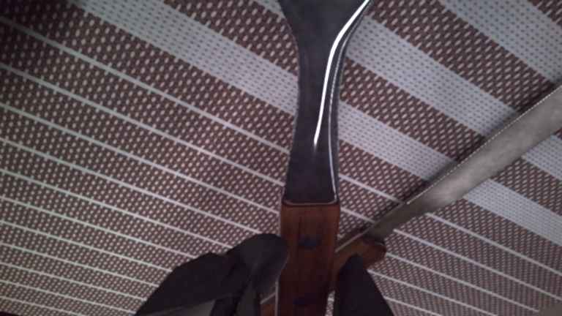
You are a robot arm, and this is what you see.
which is nearer, the surface at column 328, row 169 or the table knife at column 364, row 243 The surface at column 328, row 169
Need to know how much deeper the surface at column 62, row 26 is than the surface at column 188, row 281. 1.2 inches
Are the camera and the surface at column 62, row 235 separated by more than 8.3 inches? No
Quick one: depth of the surface at column 378, row 94? 4.9 inches
Depth to the surface at column 228, row 305, please. 3.1 inches
What depth would a depth sensor at the camera report for the surface at column 306, row 40? 2.8 inches
